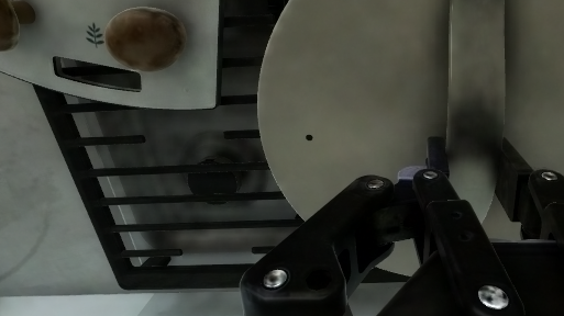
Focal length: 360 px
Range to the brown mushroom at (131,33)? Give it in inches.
11.7 inches
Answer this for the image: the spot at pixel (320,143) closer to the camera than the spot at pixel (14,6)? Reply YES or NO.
YES
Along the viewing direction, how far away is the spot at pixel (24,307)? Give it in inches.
24.3 inches
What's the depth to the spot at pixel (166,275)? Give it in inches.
19.1 inches
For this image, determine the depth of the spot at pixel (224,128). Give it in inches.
17.8 inches
